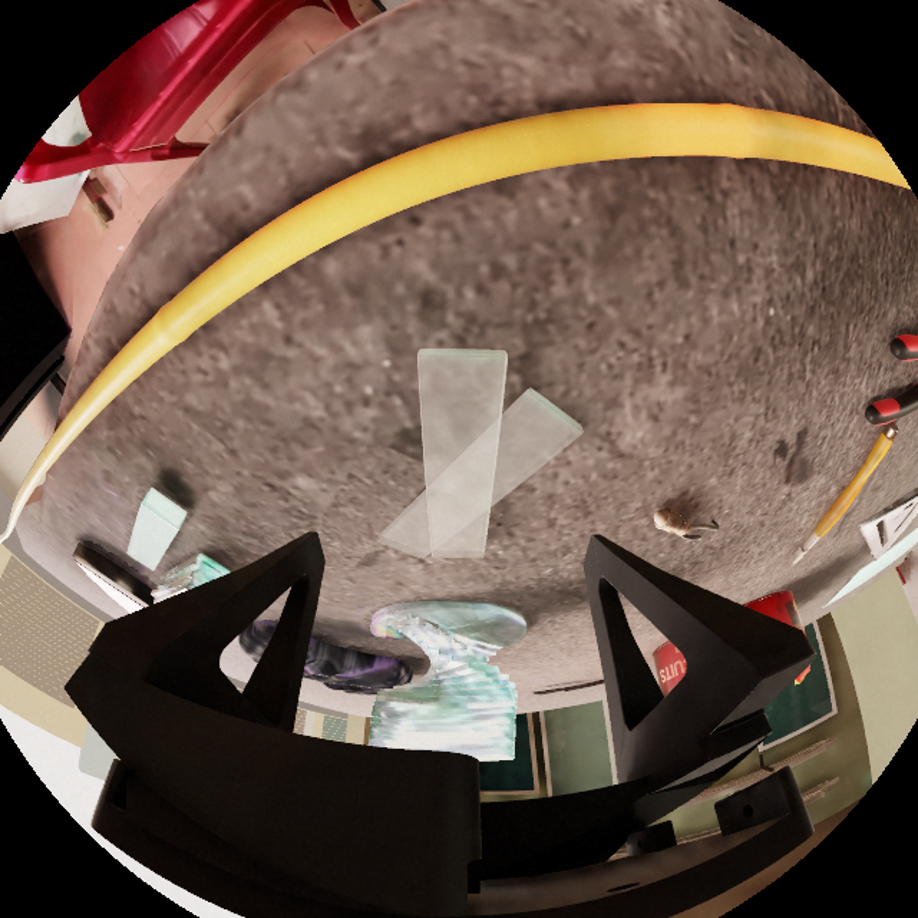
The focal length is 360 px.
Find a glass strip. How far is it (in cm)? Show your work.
Location: (453, 482)
Opposite edges: (423, 453), (497, 453)
Span in the image = 497 - 423 = 74 px
Real span: about 2.8 cm
Distance from the camera = focal length * real span / span in the image = 360 * 2.8 / 74 = 13.6 cm
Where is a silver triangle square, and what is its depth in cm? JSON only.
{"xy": [862, 527], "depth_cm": 22.2}
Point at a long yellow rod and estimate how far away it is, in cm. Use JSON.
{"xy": [452, 158], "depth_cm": 6.4}
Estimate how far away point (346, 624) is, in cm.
30.4
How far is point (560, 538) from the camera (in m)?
0.197
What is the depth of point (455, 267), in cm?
9.8
